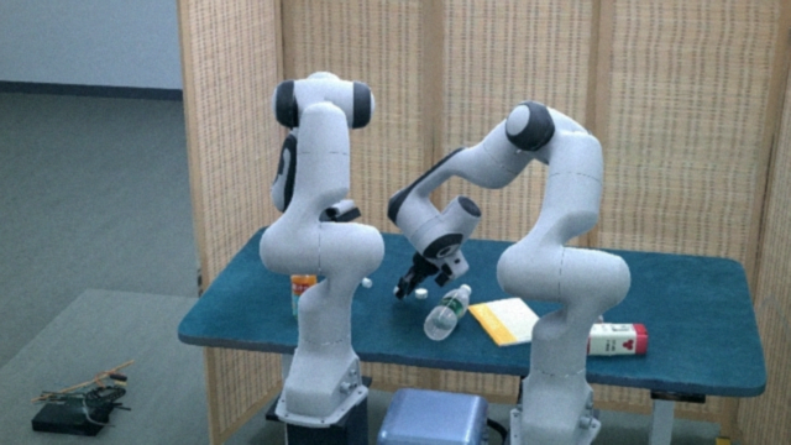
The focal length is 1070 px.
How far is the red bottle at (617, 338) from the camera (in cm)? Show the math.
True span ≈ 7.2 cm
Edges: (617, 323), (617, 354)
Span in the image = 354 - 323 = 31 px
Depth = focal length × true span / span in the image = 1070 × 7.2 / 31 = 248.5 cm
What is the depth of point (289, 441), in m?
2.331
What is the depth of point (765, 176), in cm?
312.3
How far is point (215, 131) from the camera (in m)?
3.102
